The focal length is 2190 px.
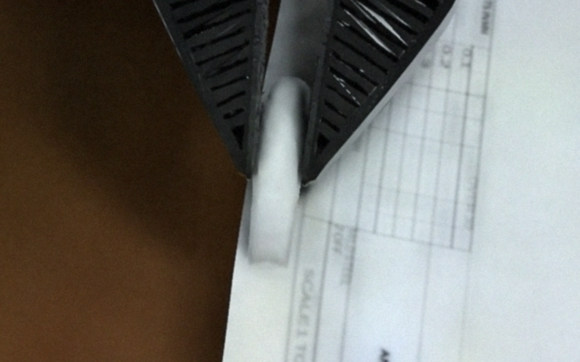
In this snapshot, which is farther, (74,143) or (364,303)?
(74,143)

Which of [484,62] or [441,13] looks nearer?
[441,13]

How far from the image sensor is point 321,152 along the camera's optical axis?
44.7 cm

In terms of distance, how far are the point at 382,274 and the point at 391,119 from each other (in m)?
0.04

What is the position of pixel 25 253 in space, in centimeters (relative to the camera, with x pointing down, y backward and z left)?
(1.6, -48.4, 5.8)

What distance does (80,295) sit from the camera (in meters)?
0.48

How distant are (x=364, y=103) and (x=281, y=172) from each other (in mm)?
22

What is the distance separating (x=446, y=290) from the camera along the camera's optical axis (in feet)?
1.50

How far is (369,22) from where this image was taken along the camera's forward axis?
17.68 inches

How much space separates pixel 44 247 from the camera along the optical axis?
485mm

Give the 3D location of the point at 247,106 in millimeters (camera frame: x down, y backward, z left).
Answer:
(-15, -447, 9)

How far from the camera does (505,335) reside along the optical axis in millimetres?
455

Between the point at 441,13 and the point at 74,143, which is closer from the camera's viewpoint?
the point at 441,13

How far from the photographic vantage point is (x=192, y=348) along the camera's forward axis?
47.3cm

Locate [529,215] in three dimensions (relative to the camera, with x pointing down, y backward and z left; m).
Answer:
(0.007, -0.470, -0.051)

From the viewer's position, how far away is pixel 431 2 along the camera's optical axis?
450mm

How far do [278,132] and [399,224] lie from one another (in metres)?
0.03

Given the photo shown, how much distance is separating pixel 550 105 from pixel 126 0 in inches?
4.15

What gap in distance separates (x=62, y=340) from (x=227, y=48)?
7.6 cm

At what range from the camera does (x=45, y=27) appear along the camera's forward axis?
51.4 cm

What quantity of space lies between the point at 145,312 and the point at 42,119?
0.06 metres
